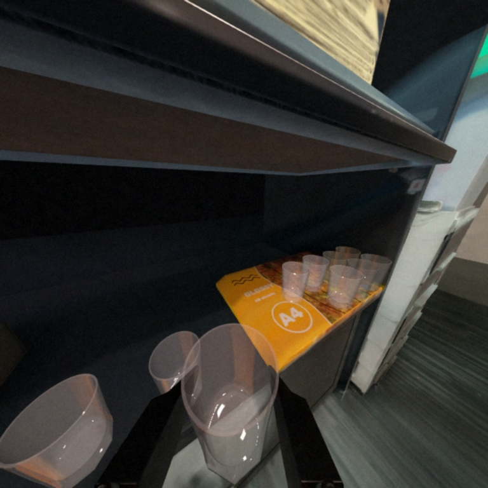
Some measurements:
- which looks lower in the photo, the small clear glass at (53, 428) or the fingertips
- the small clear glass at (53, 428)
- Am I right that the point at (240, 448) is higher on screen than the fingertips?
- no
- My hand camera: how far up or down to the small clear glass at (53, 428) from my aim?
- down 0.077m
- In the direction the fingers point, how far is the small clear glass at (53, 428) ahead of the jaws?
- about 0.039m
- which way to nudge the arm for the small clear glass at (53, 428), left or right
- left
